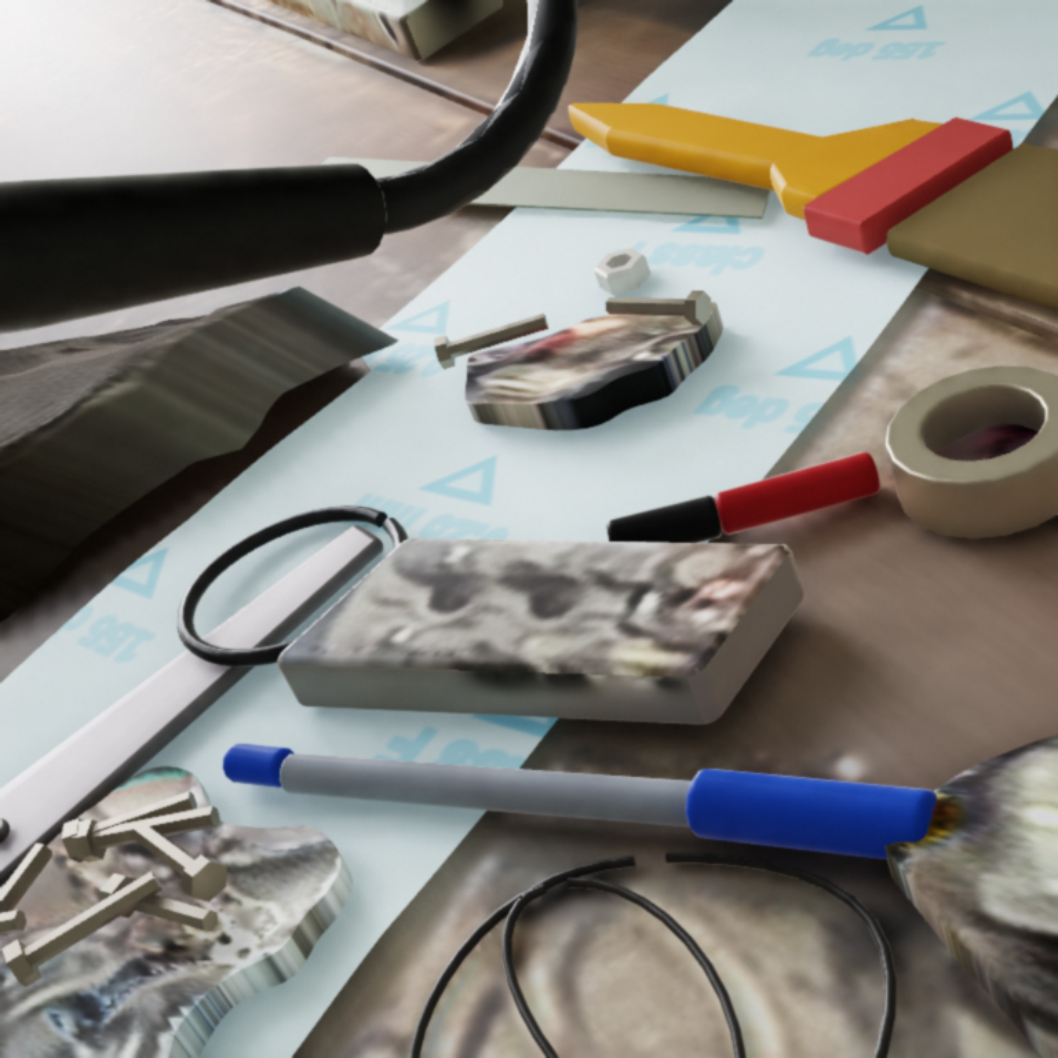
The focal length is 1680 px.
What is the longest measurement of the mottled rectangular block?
95 millimetres.
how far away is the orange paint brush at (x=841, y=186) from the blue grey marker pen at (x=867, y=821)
204 millimetres.
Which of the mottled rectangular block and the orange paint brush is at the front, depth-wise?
The mottled rectangular block.
